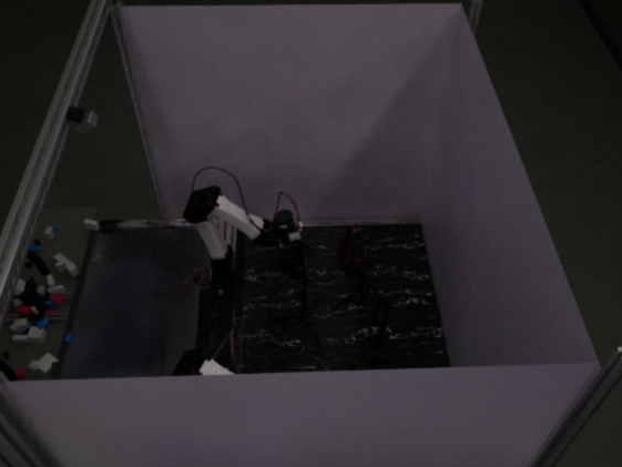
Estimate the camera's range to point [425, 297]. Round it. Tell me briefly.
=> Depth: 2.3 m.
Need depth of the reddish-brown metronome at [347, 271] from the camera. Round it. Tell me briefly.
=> Close to 2.3 m.
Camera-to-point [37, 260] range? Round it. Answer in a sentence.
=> The camera is 2.0 m from point [37, 260].
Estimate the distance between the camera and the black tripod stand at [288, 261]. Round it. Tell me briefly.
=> Roughly 1.9 m from the viewpoint.
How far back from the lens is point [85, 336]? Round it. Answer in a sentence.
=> The camera is 2.1 m from point [85, 336].
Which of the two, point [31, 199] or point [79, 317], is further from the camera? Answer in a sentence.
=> My answer is point [79, 317].
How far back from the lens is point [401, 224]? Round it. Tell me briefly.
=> Depth: 2.5 m.
